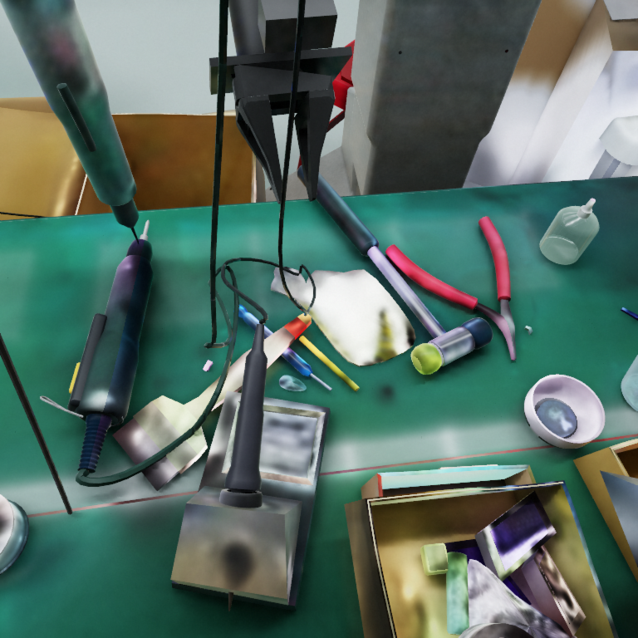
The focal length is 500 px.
<question>Depth of the black soldering iron at (257,363) from the viewer?</question>
<answer>386 mm.</answer>
<question>Is the electric screwdriver at (94,376) at less than 200 mm from the camera?</question>
<answer>No.</answer>
<question>What's the camera depth reading for the hanging power screwdriver at (65,61)?</question>
<answer>331 mm.</answer>
<question>So which is further, the red handled pliers at (502,267) or the point at (130,415)?</question>
<answer>The red handled pliers at (502,267).</answer>
<question>Depth reading at the point at (594,321)?</question>
<answer>531 mm.</answer>
<question>What's the distance to the point at (557,501) from the camera position?</question>
<answer>368 mm.</answer>
